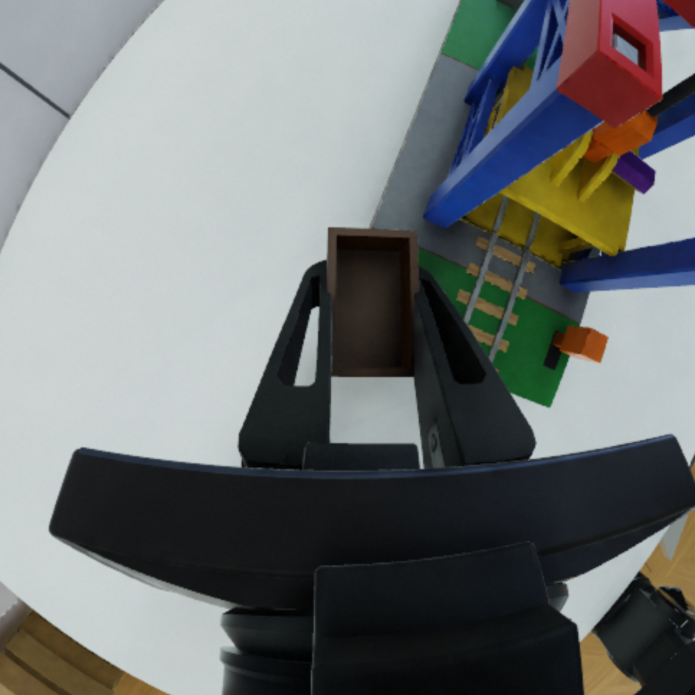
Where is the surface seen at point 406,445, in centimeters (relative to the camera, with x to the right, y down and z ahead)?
(0.9, 1.6, 6.1)

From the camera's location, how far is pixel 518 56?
110 millimetres

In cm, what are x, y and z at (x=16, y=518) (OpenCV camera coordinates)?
(-26.8, 15.0, 22.0)

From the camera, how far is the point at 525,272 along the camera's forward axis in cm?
16.7

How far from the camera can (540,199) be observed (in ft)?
0.40

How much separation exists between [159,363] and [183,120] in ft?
0.50

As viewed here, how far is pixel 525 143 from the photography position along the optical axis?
74 mm

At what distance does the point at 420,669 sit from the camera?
0.02m

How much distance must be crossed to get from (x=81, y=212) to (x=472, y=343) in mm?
246

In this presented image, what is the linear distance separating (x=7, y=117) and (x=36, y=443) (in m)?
0.22

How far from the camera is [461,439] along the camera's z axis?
0.07 meters

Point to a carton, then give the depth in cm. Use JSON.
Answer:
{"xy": [72, 651], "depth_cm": 65.6}

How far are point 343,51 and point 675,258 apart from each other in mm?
223

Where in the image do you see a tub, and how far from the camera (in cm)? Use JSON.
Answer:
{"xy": [376, 264], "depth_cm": 12.2}

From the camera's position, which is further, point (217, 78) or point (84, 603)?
point (84, 603)

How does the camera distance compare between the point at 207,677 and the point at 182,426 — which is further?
the point at 207,677

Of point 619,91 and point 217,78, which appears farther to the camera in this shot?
point 217,78

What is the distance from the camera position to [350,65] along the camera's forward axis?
7.93 inches

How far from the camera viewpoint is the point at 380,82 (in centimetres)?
20.4
